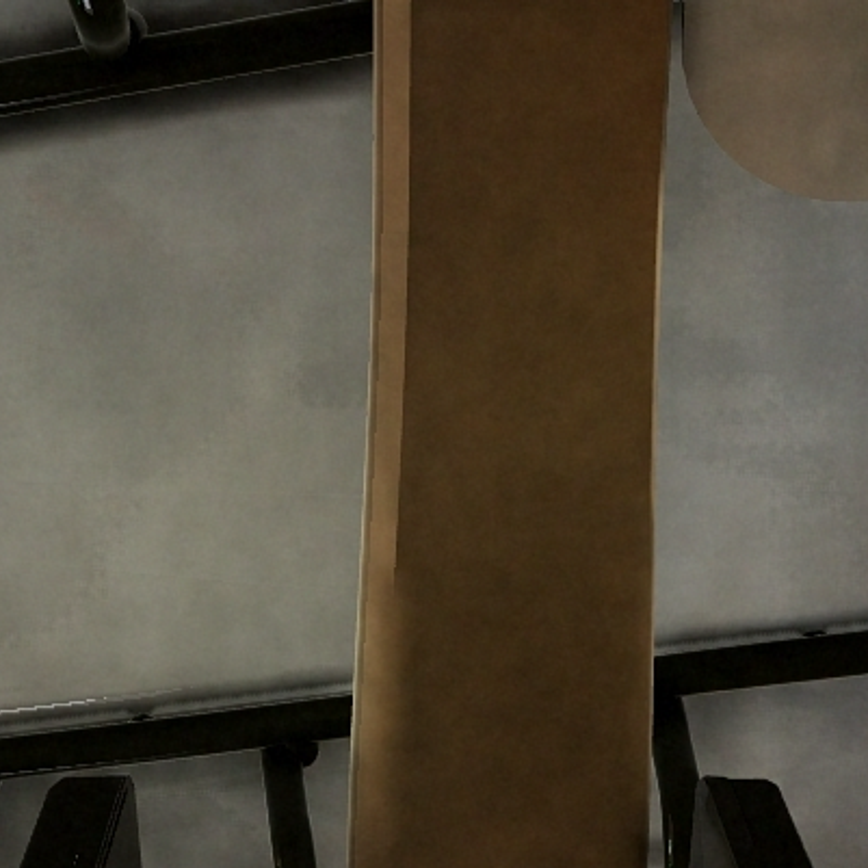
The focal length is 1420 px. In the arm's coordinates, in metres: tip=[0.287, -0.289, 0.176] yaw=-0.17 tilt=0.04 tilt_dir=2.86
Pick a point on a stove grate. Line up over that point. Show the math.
Stove grate: at (72, 79)
Going straight down, the gripper lands at: (431, 417)
Error right in the picture: about -0.050 m
Error up in the picture: about 0.049 m
Picture right, in the arm's axes = (cos(yaw), sin(yaw)) = (cos(-0.17), sin(-0.17)) = (0.986, -0.169)
Picture up, in the arm's axes = (-sin(yaw), cos(yaw)) = (0.169, 0.986)
Move = error right * picture right + error up * picture up = -0.050 * (0.986, -0.169) + 0.049 * (0.169, 0.986) = (-0.041, 0.057) m
Goal = tip + move = (0.287, -0.289) + (-0.041, 0.057) = (0.246, -0.232) m
Distance to move = sqrt((-0.041)^2 + 0.057^2) = 0.070 m
Already lined up (within 0.02 m)? 0.070 >= 0.02, so no
